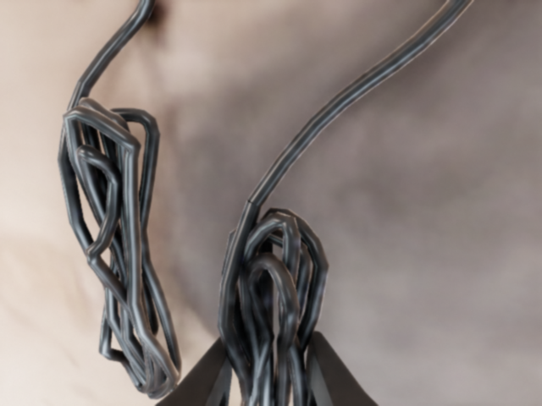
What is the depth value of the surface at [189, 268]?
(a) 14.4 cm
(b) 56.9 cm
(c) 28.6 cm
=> (a) 14.4 cm
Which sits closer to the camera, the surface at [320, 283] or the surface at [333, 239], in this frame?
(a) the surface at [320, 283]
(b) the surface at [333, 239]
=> (a) the surface at [320, 283]
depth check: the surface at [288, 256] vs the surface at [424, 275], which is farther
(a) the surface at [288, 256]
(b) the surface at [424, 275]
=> (b) the surface at [424, 275]
